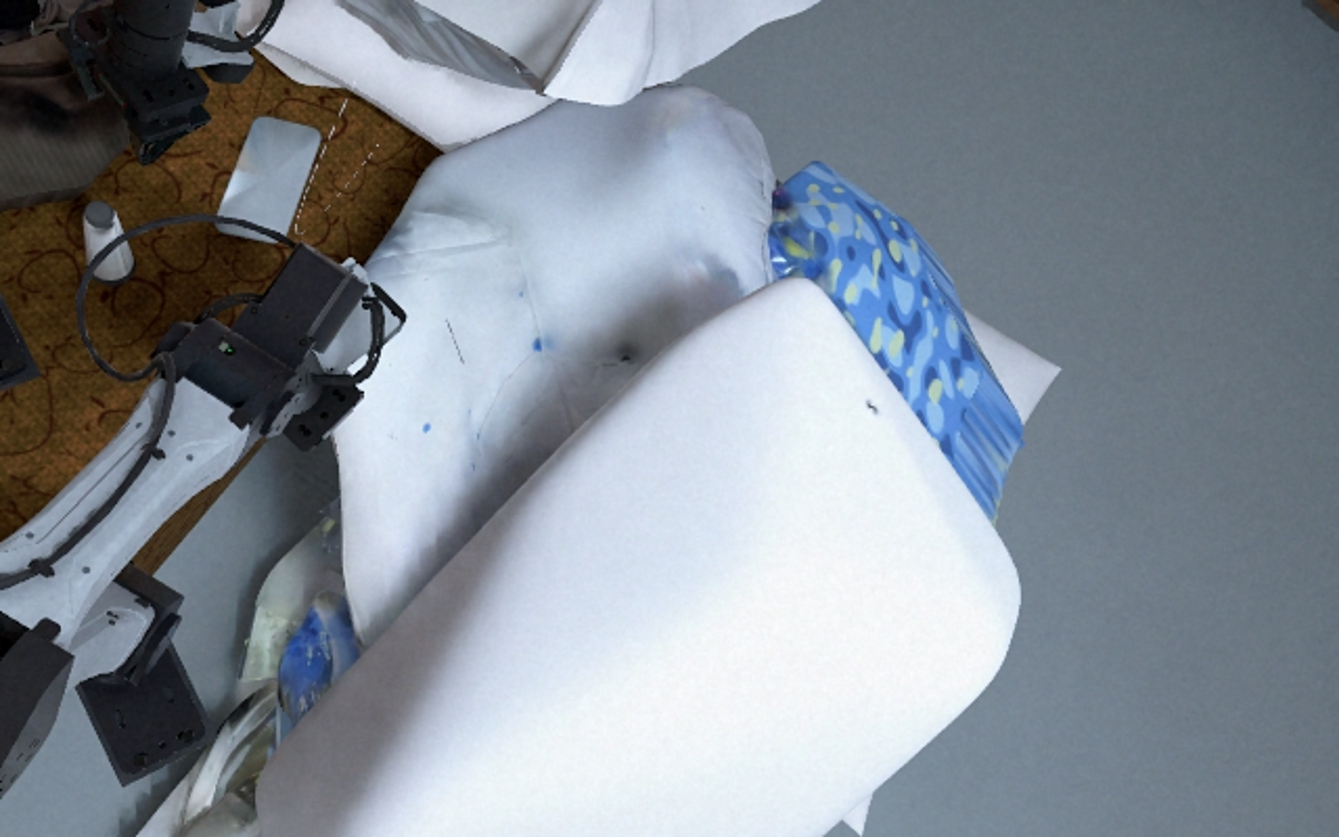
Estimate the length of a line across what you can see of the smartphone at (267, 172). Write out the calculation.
True size ≈ 7.5 cm
Edge pixels: (237, 161), (304, 185)
Size in the image = √((304 − 237)² + (185 − 161)²) = 71 px
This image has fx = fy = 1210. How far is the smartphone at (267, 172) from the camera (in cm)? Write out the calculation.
Depth = focal length × true size / size in the image = 1210 × 7.5 / 71 = 127.8 cm
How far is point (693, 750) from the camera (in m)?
0.91
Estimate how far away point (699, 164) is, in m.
1.22
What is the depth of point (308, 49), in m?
1.29
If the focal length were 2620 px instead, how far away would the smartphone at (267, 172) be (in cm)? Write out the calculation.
Depth = focal length × true size / size in the image = 2620 × 7.5 / 71 = 276.8 cm
